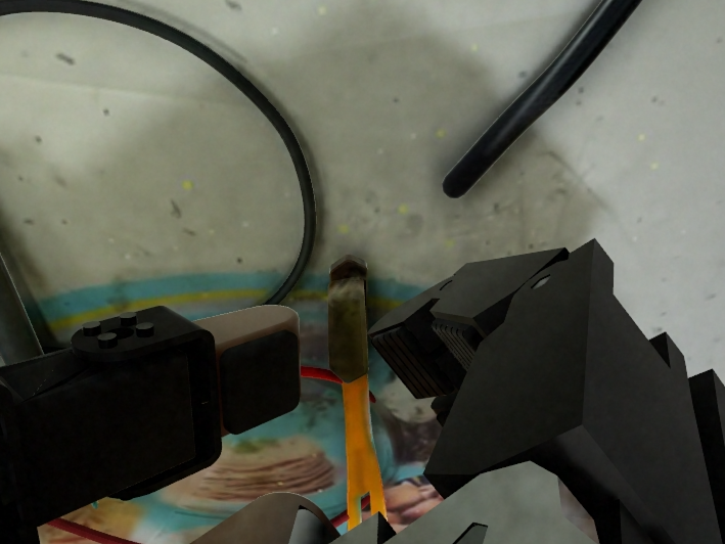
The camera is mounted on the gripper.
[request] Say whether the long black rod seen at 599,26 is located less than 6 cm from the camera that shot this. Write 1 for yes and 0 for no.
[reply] 0
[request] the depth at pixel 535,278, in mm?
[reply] About 108 mm from the camera.
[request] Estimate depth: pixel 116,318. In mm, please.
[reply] 150 mm, roughly.
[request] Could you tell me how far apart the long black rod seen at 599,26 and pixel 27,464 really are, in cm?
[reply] Somewhere around 16.0 cm.
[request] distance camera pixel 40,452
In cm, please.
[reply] Its depth is about 12.6 cm.
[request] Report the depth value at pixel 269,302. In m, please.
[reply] The camera is 0.202 m from pixel 269,302.
